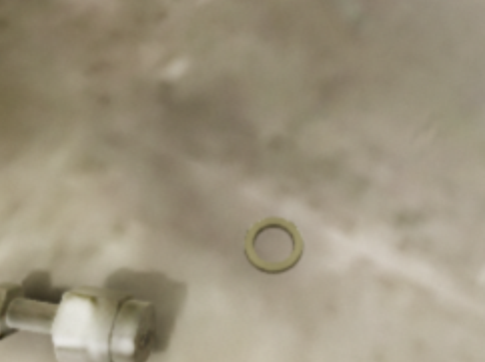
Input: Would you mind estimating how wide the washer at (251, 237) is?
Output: 0.018 meters
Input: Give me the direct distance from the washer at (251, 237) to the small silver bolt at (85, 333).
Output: 0.056 meters
